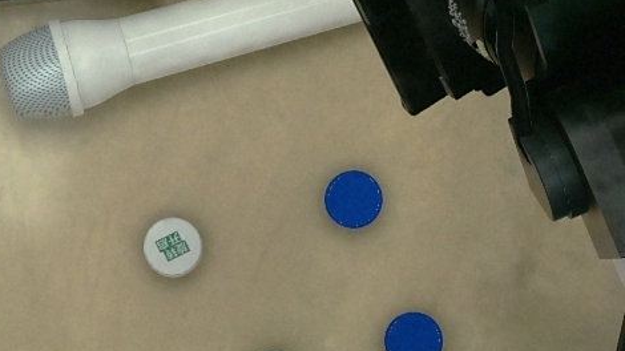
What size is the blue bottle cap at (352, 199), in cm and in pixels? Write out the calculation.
Actual size ≈ 3.0 cm
Opposite edges: (332, 220), (373, 179)
Size in pixels = √((373 - 332)² + (220 - 179)²) = 58 px
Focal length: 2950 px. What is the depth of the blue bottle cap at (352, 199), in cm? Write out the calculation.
Distance = focal length × actual size / size in pixels = 2950 × 3.0 / 58 = 152.6 cm
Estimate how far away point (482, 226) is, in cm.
151.0
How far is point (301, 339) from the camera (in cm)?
150.8
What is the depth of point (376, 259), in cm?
150.9
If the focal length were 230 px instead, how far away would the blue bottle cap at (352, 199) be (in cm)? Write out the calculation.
Distance = focal length × actual size / size in pixels = 230 × 3.0 / 58 = 11.9 cm
